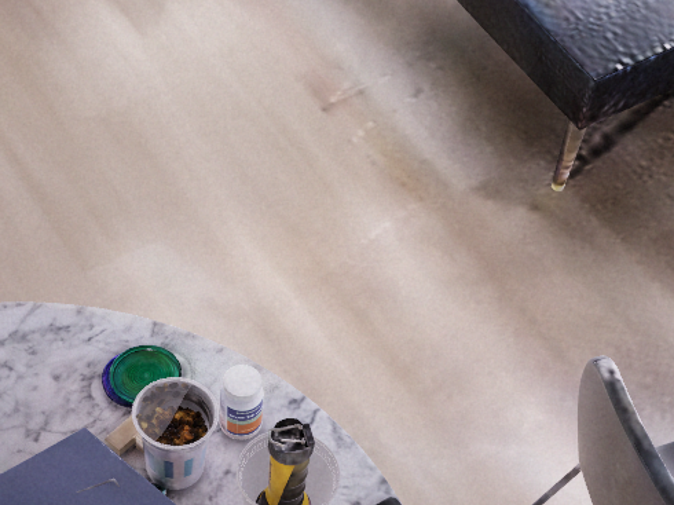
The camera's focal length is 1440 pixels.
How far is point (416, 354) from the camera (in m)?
2.859
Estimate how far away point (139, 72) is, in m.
3.188
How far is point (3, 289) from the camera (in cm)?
280.4
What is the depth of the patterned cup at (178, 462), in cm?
173.8
